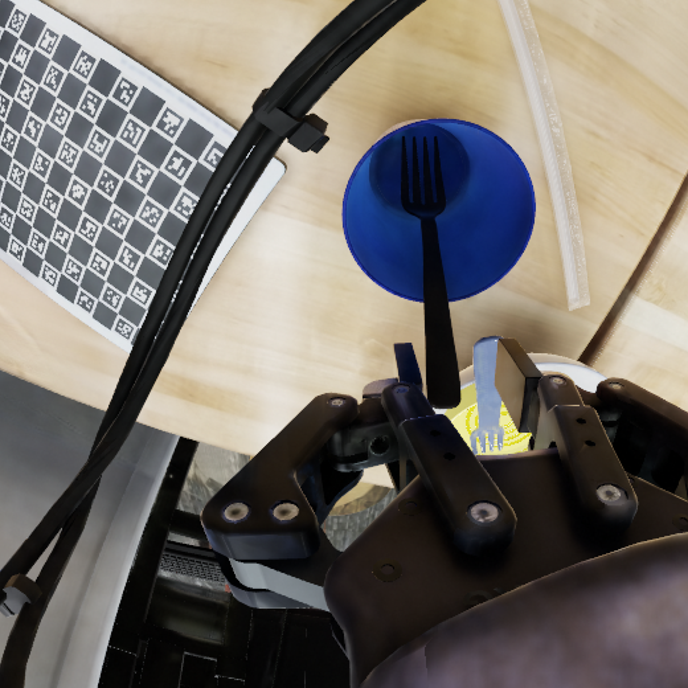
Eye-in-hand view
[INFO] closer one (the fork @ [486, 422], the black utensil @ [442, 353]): the black utensil
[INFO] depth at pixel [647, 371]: 0.32 m
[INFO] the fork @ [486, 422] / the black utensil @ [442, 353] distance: 0.13 m
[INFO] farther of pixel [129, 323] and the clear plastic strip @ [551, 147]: pixel [129, 323]
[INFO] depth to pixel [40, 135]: 0.23 m
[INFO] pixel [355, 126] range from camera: 0.23 m
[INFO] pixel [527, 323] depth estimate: 0.30 m
